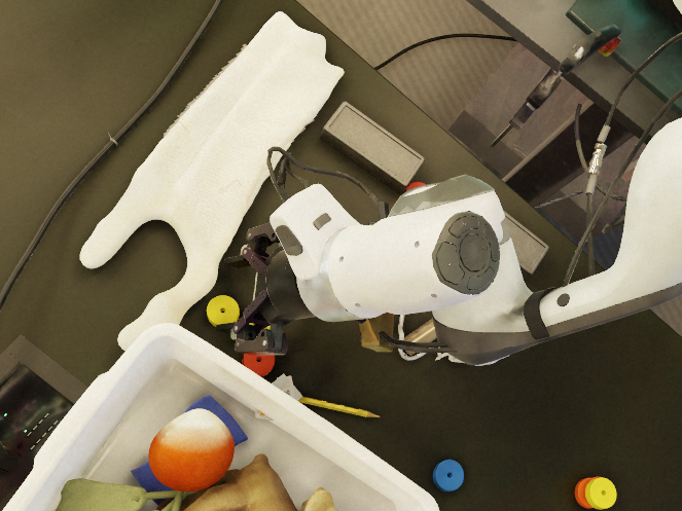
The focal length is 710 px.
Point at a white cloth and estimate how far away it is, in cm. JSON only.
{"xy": [180, 184], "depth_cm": 81.4}
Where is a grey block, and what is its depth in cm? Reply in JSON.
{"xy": [400, 163], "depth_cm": 89.3}
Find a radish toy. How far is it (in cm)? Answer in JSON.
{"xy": [205, 450], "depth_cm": 68.6}
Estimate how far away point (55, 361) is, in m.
0.758
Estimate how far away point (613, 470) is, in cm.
90.9
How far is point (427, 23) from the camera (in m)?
1.846
